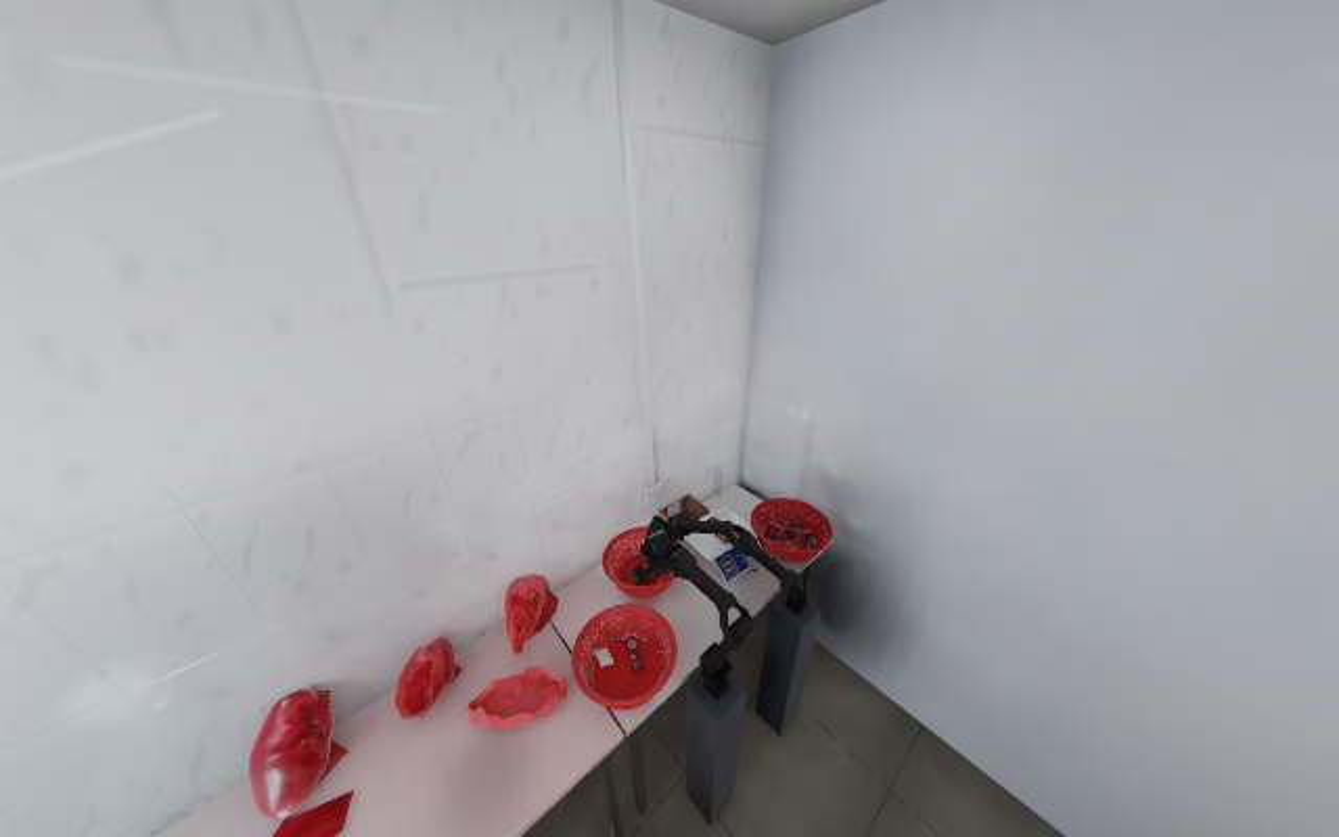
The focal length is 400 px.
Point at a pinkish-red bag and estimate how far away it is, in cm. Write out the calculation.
Location: (488, 710)
Edge pixels: (509, 675), (525, 723)
Apparent size = √((525 − 509)² + (723 − 675)²) = 51 px
Real size ≈ 15.0 cm
Distance from the camera = focal length × real size ÷ apparent size = 400 × 15.0 ÷ 51 = 117.6 cm
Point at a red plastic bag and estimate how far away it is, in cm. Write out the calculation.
Location: (291, 758)
Edge pixels: (261, 724), (323, 776)
Apparent size = √((323 − 261)² + (776 − 724)²) = 81 px
Real size ≈ 22.0 cm
Distance from the camera = focal length × real size ÷ apparent size = 400 × 22.0 ÷ 81 = 108.6 cm
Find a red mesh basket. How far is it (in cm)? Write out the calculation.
Location: (662, 651)
Edge pixels: (589, 621), (658, 690)
Apparent size = √((658 − 589)² + (690 − 621)²) = 98 px
Real size ≈ 33.6 cm
Distance from the camera = focal length × real size ÷ apparent size = 400 × 33.6 ÷ 98 = 137.1 cm
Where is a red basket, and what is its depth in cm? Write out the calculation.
Location: (796, 507)
Edge pixels: (753, 530), (832, 530)
Apparent size = 832 − 753 = 79 px
Real size ≈ 35.8 cm
Distance from the camera = focal length × real size ÷ apparent size = 400 × 35.8 ÷ 79 = 181.3 cm
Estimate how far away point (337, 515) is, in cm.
106.6
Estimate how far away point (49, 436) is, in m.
0.723
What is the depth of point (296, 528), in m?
1.014
